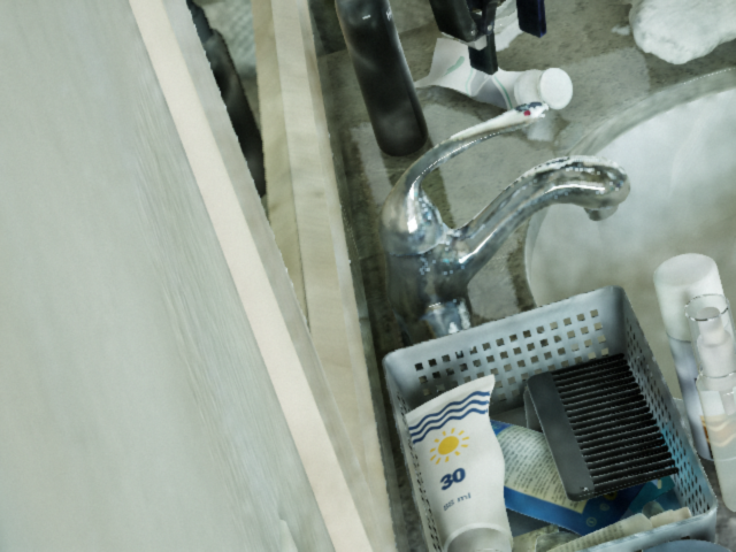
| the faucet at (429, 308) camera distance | 1.3 m |
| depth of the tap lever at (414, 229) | 1.3 m |
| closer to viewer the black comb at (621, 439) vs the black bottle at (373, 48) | The black comb |
